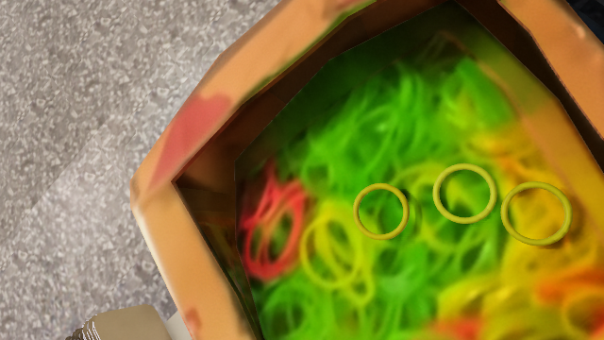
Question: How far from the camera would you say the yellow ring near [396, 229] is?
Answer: about 5.7 in

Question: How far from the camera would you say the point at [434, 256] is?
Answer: about 5.7 in

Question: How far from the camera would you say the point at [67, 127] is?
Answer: about 47.9 in

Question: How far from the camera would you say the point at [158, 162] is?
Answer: about 6.6 in

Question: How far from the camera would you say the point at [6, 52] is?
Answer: about 53.3 in

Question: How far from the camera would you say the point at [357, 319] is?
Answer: about 6.1 in

